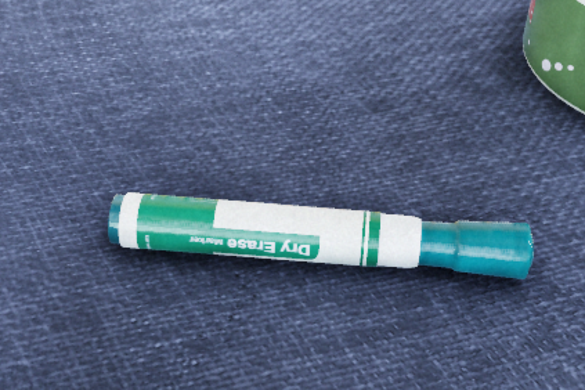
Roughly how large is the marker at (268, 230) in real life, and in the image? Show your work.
True span ≈ 9.7 cm
Opposite edges: (109, 218), (420, 242)
Apparent span = √((420 - 109)² + (242 - 218)²) = 312 px
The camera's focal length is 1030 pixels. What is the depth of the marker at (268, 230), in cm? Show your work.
Distance from the camera = focal length · true span / apparent span = 1030 · 9.7 / 312 = 32.0 cm
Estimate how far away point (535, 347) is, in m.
0.31
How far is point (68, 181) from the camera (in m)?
0.35
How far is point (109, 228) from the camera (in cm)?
31.9
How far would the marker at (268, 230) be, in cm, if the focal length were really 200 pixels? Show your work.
Distance from the camera = focal length · true span / apparent span = 200 · 9.7 / 312 = 6.2 cm
